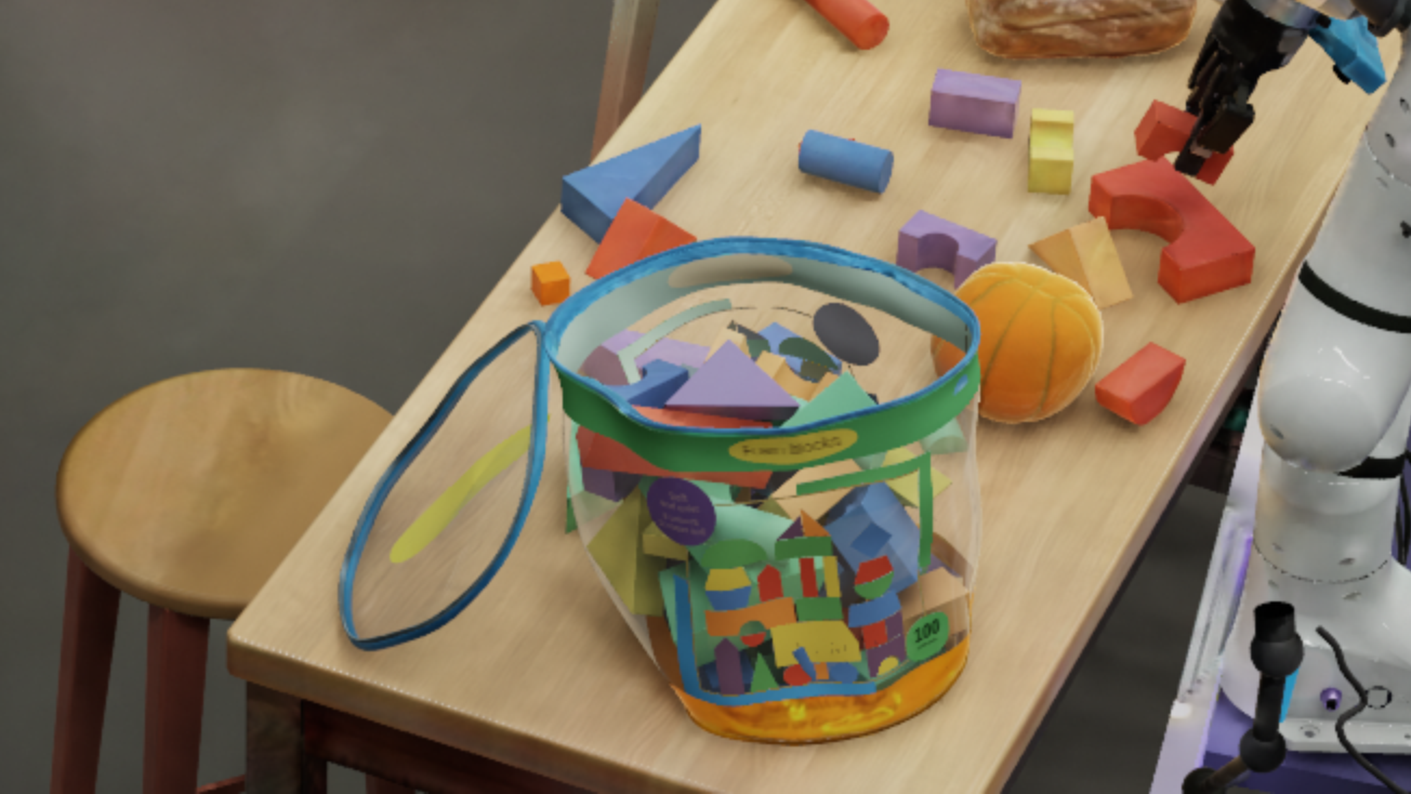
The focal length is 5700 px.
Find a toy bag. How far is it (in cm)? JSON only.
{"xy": [836, 537], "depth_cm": 427.8}
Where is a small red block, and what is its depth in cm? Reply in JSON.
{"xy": [1158, 135], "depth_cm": 484.0}
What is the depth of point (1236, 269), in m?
4.852
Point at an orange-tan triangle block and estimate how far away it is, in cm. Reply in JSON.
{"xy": [1067, 254], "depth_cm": 483.9}
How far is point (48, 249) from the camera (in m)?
6.455
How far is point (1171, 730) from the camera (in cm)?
452.2
